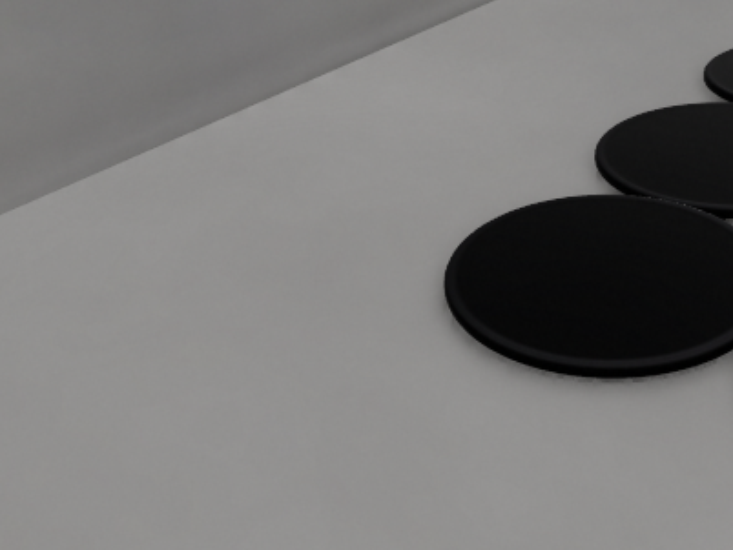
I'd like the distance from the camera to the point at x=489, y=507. Roughly 0.204 m
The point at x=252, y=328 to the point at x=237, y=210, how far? Roughly 0.095 m
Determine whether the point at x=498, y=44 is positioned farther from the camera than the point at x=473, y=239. Yes
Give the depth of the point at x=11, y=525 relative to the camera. Roughly 0.226 m
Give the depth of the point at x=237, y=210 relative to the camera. Roughly 0.368 m
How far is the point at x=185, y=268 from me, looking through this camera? Roughly 0.330 m
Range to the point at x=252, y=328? Roughly 0.288 m
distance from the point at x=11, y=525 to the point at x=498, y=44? Roughly 0.407 m
